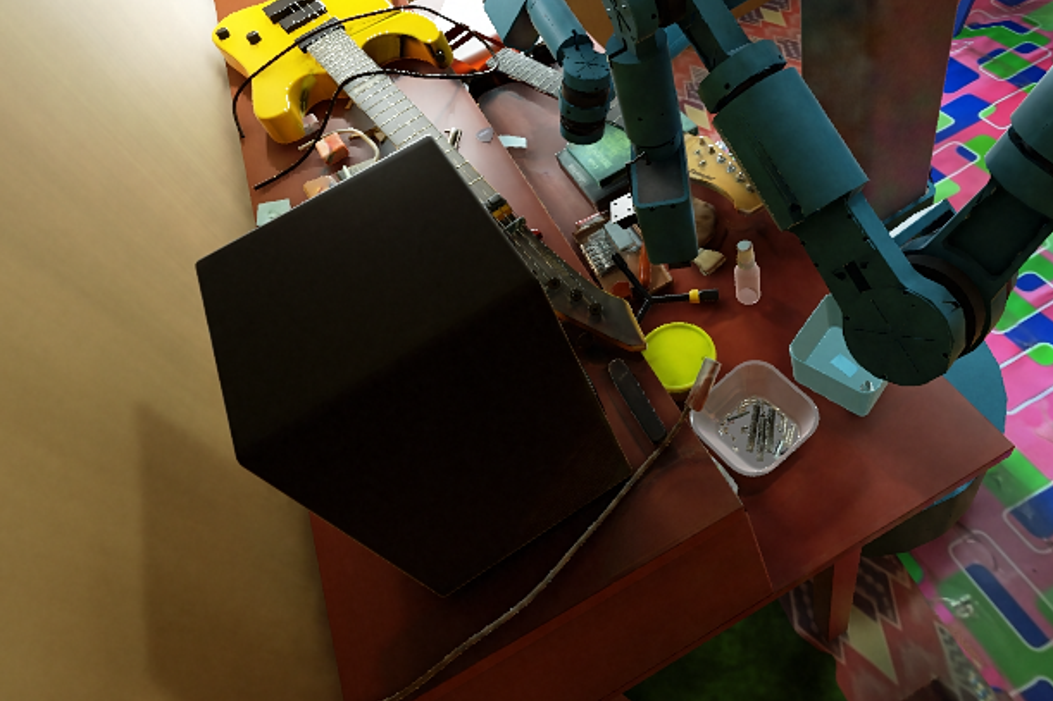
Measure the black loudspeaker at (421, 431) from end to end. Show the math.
Real size ≈ 28.0 cm
Opposite edges: (297, 205), (494, 564)
Apparent size = √((494 - 297)² + (564 - 205)²) = 409 px
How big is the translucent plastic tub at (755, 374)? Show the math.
Real size ≈ 11.8 cm
Opposite edges: (718, 454), (790, 382)
Apparent size = √((790 - 718)² + (454 - 382)²) = 102 px
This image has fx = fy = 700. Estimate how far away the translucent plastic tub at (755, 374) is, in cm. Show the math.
Depth = focal length · real size / apparent size = 700 · 11.8 / 102 = 81.0 cm
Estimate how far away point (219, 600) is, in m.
0.426
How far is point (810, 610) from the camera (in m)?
1.429
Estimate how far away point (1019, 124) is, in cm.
41.6
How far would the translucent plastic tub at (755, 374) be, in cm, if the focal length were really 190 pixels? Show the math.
Depth = focal length · real size / apparent size = 190 · 11.8 / 102 = 22.0 cm
